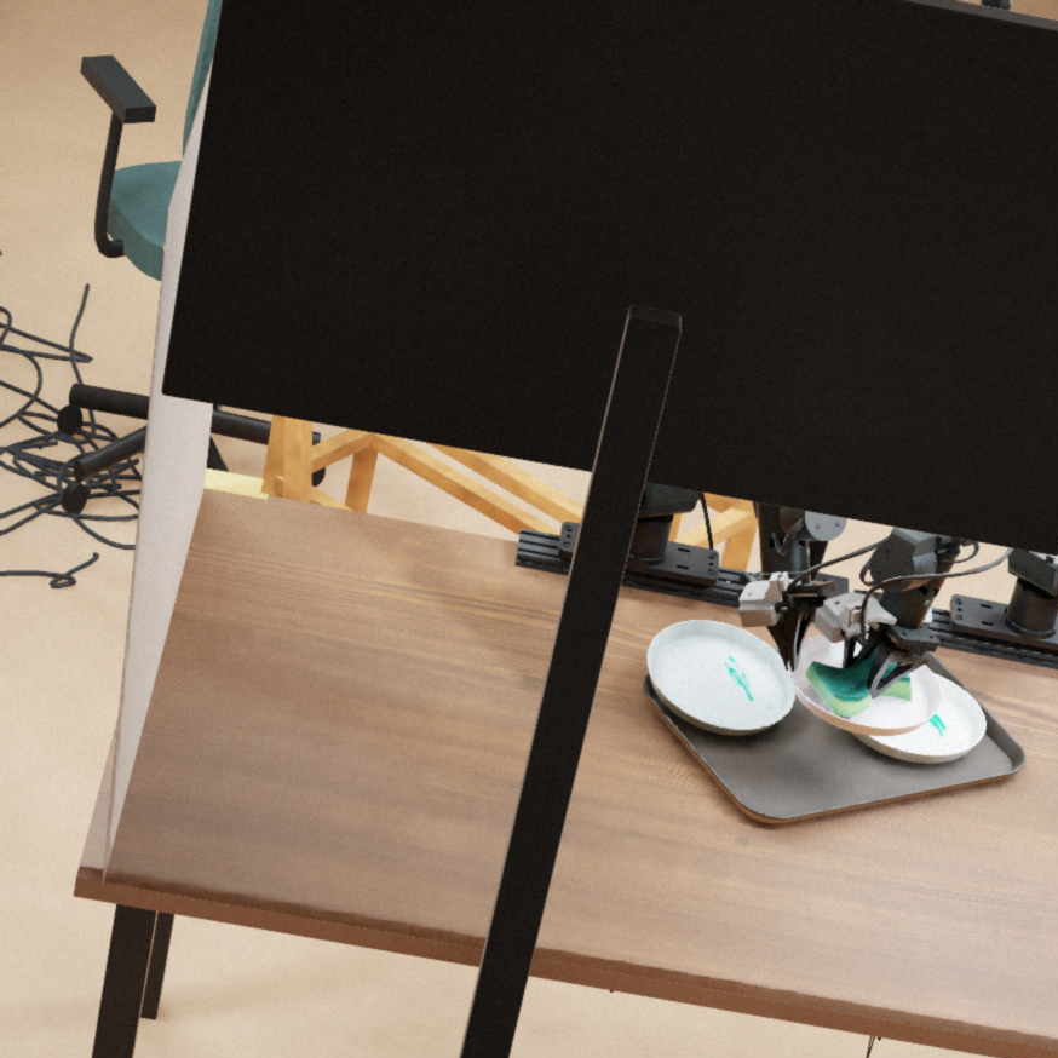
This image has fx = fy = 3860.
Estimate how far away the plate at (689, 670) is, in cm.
461.2
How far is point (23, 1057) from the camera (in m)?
4.973
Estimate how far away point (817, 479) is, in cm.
371.3
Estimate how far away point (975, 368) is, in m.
3.649
